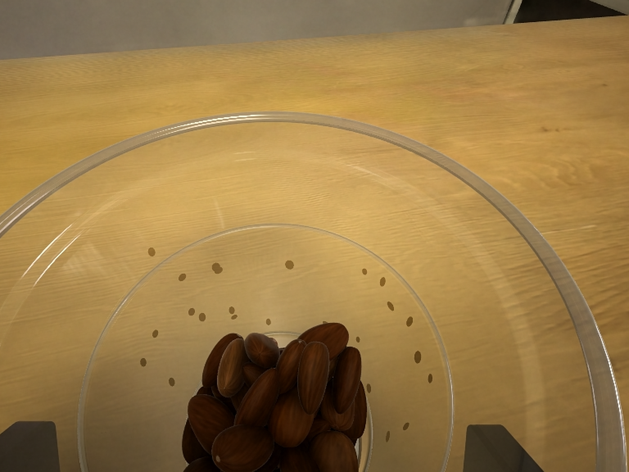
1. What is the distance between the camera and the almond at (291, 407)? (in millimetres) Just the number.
106
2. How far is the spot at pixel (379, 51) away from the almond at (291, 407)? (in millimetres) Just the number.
435
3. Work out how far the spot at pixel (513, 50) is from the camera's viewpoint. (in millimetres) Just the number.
435
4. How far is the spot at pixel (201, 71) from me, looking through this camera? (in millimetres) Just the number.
375
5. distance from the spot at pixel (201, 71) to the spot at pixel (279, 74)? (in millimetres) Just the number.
90
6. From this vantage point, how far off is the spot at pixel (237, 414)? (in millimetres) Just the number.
102
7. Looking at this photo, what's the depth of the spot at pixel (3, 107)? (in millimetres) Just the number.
311
